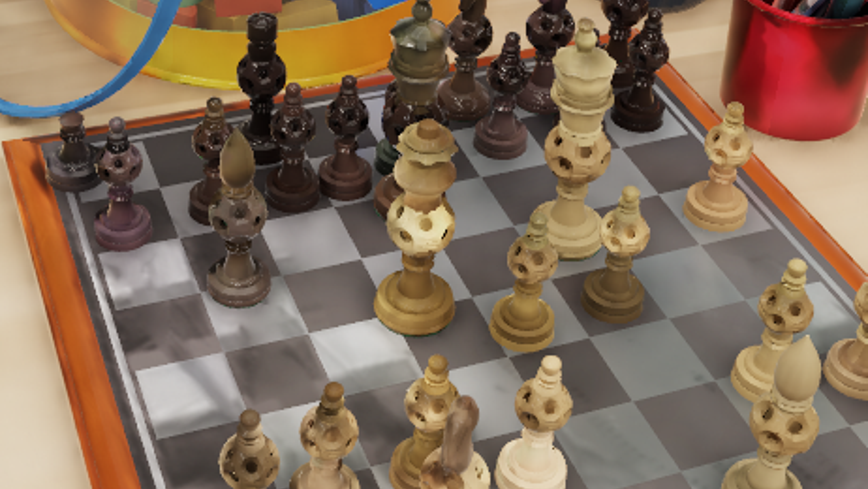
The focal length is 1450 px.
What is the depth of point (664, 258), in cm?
68.6
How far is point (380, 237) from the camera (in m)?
0.699
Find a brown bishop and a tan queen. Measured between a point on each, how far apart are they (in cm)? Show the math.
Brown bishop: pixel (248, 213), depth ≈ 63.3 cm
Tan queen: pixel (403, 296), depth ≈ 64.6 cm
Difference in the image plane ≈ 7.8 cm
Depth difference = 64.6 − 63.3 = 1.3 cm
Distance = √(difference in the image plane² + depth difference²) = √(7.8² + 1.3²) = 7.9 cm
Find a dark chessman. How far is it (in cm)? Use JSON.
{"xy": [470, 25], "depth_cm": 74.6}
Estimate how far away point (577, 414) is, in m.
0.609
